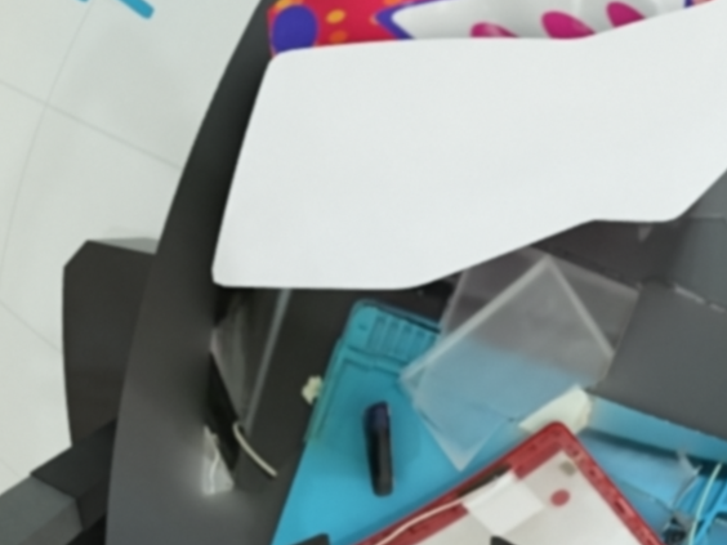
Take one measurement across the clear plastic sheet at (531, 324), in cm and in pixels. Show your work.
Real size: about 11.0 cm
Endpoints: (411, 403), (604, 277)
Size in pixels = sqrt((604 - 411)^2 + (403 - 277)^2) = 230 px
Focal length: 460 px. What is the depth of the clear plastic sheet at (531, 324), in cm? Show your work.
Distance from the camera = focal length * real size / size in pixels = 460 * 11.0 / 230 = 22.0 cm
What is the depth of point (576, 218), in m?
0.112
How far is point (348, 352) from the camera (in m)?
0.206
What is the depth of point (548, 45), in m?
0.111
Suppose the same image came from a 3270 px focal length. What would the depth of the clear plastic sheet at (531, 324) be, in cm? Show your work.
Distance from the camera = focal length * real size / size in pixels = 3270 * 11.0 / 230 = 156.4 cm
